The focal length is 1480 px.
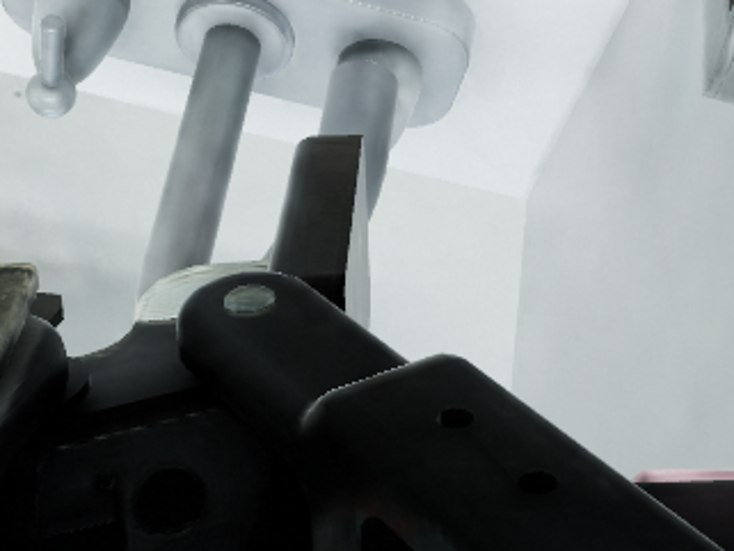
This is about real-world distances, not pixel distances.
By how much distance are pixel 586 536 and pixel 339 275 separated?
0.164ft

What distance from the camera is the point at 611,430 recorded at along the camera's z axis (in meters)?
0.394

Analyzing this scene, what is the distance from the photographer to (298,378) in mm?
111

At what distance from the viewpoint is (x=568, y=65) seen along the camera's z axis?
20.12 inches

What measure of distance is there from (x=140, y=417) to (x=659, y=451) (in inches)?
9.88

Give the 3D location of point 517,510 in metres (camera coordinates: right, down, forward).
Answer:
(0.009, 0.014, 0.088)

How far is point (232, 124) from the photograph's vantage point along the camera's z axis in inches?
18.33

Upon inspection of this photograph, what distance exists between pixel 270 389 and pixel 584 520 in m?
0.031

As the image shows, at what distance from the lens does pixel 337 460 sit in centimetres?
10.0

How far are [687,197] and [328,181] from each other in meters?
0.241

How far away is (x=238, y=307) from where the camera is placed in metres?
0.121

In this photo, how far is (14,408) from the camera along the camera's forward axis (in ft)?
0.359

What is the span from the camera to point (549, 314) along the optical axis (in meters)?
0.493

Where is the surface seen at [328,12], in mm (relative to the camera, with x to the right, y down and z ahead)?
(-13, -86, 483)
